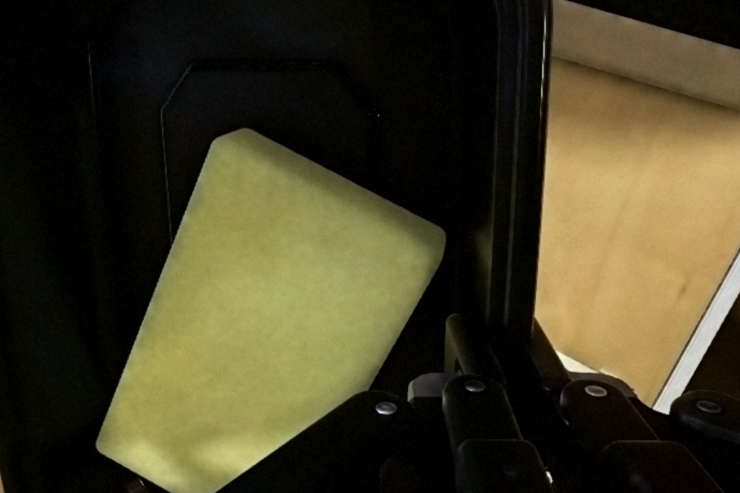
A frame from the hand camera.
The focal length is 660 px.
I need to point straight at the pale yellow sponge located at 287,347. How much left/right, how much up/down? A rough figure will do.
You point straight at the pale yellow sponge located at 287,347 after moving 5 cm left and 1 cm down.

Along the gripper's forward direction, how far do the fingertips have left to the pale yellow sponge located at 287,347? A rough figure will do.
The gripper's remaining advance to be level with the pale yellow sponge located at 287,347 is 1 cm.

